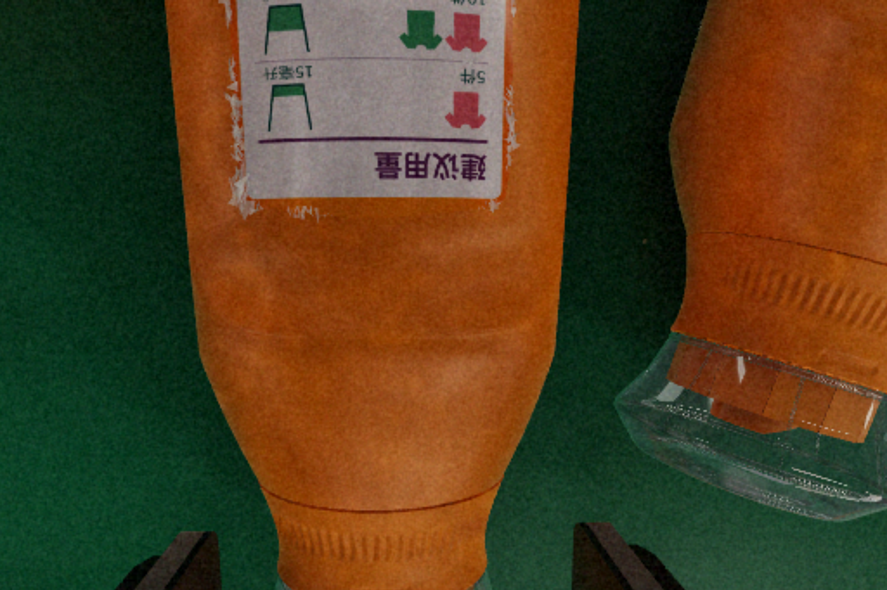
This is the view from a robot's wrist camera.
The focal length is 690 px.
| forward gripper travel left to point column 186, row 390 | 4.7cm |
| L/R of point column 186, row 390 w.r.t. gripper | left |
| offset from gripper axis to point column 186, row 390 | 5.9cm left; 3.0cm up |
